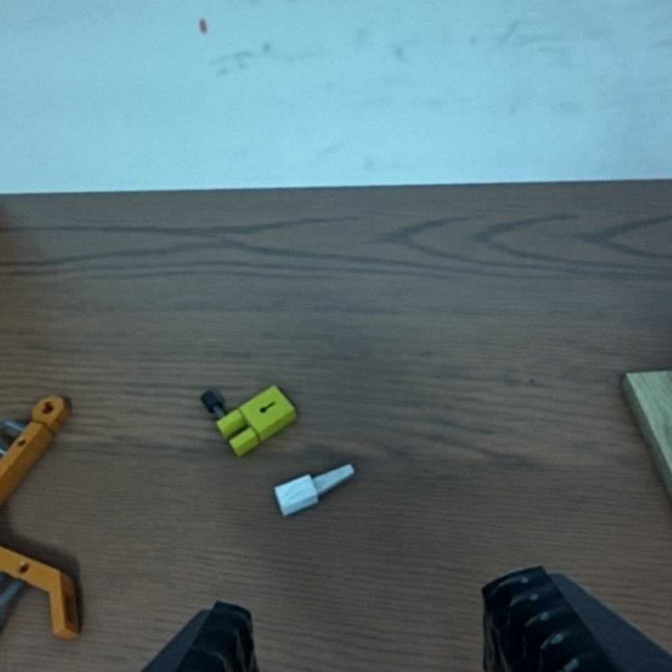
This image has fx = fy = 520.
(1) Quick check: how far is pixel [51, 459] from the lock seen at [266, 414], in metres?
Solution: About 0.179 metres.
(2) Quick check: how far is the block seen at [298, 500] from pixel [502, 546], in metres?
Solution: About 0.140 metres.
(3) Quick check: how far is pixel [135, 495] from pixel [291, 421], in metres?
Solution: About 0.130 metres.
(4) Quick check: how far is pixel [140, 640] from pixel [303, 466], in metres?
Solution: About 0.151 metres.
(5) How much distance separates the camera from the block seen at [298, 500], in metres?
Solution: About 0.368 metres.
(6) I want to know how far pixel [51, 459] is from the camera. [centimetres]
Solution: About 42.8 centimetres.
